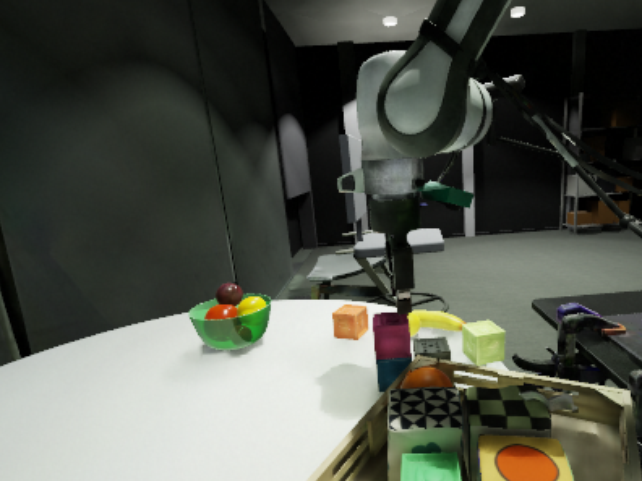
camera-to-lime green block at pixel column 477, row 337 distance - 60 centimetres
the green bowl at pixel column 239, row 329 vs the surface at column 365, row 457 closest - the surface at column 365, row 457
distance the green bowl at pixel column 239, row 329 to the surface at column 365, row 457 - 39 centimetres
